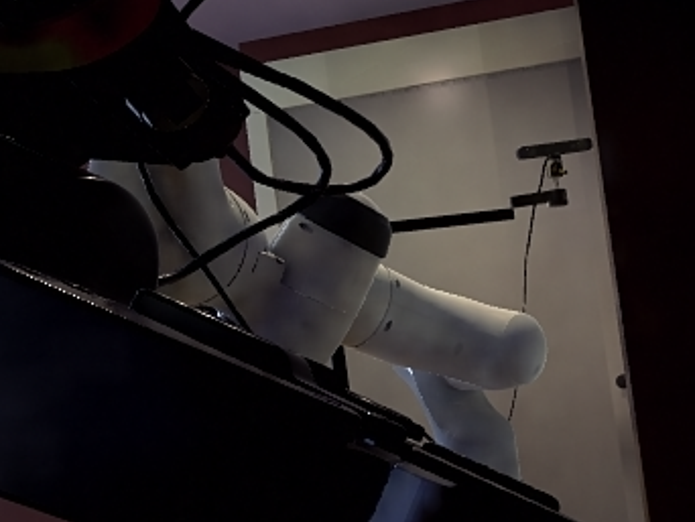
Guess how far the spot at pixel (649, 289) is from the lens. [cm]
22.5 cm
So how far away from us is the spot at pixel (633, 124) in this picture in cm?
22.7 cm
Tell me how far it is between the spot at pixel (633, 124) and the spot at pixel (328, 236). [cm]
39.1 cm
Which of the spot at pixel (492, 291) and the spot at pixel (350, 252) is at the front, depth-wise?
the spot at pixel (350, 252)
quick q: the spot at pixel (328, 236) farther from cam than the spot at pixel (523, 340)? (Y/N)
N
